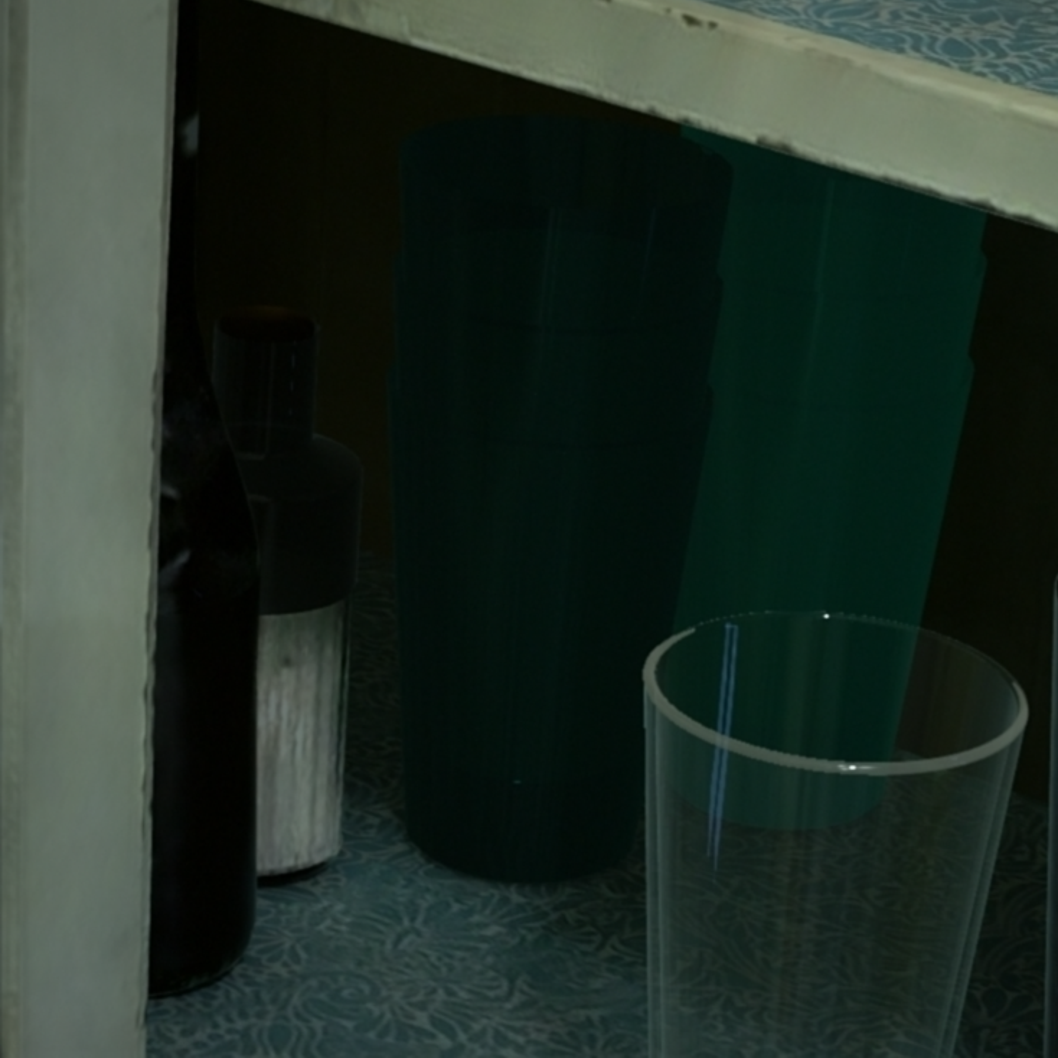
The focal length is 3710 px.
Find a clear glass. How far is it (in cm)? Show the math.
Pixel: (790, 728)
Endpoints: (645, 834), (1001, 834)
Size in pixels = 1001 - 645 = 356 px
Real size ≈ 8.0 cm
Distance = focal length · real size / size in pixels = 3710 · 8.0 / 356 = 83.4 cm
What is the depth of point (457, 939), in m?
0.998
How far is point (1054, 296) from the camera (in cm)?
106.4
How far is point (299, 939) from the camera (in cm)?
99.0
